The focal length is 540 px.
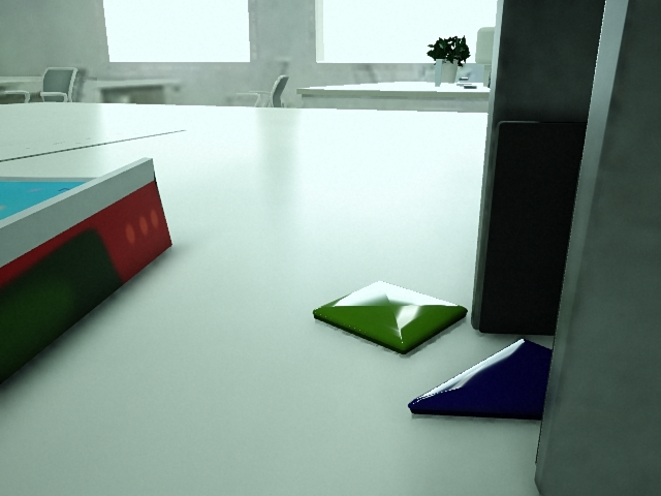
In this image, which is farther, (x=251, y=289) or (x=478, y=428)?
(x=251, y=289)

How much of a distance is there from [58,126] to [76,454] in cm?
63.6

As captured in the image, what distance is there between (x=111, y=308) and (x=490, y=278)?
0.102 m

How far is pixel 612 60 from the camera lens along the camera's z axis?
6.2 centimetres

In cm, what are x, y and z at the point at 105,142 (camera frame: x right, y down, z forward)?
(-20.5, -9.6, 49.1)

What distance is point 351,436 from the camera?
98mm

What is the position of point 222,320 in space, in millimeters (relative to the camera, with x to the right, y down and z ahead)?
(-29, 19, 142)

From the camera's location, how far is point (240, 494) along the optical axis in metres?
0.084

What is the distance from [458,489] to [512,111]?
80 millimetres

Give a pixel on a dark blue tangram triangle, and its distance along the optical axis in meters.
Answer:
[474, 389], 0.106 meters

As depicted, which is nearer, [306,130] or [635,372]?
[635,372]

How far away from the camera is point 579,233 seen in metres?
0.070

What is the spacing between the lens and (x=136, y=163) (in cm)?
18.0

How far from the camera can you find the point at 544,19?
114 millimetres

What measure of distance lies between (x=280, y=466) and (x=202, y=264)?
106mm

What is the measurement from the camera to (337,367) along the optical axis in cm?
12.0

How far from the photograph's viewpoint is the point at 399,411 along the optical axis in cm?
10.5

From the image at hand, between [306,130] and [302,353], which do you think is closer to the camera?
[302,353]

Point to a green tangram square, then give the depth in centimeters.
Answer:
[364, 317], 13.6 centimeters
